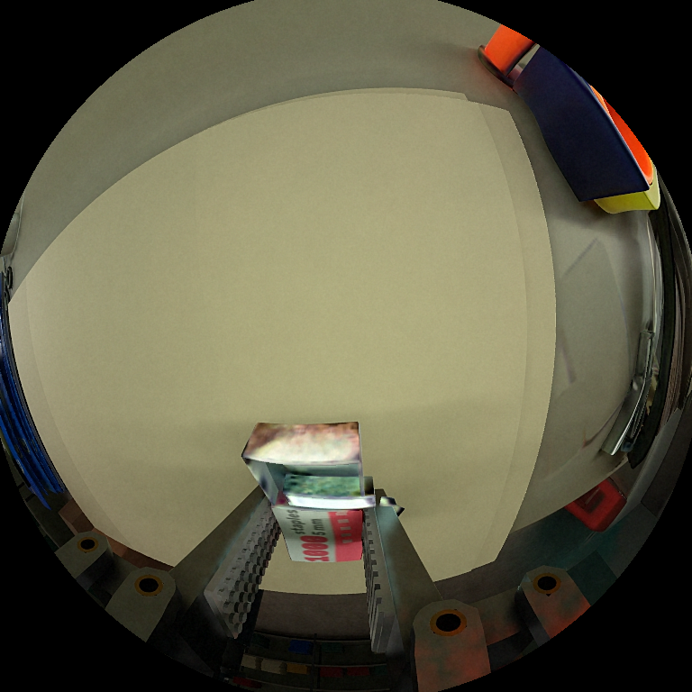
I'd like to know which is nearer the camera: pixel (178, 519) or pixel (180, 320).

Pixel (180, 320)

how far is the beige sheet at (530, 440) from pixel (342, 175) in real life

18.9 cm

please estimate depth for the beige sheet at (530, 440)

12.4 cm

What's the 3D distance pixel (92, 268) to pixel (195, 232)?

9.9 cm

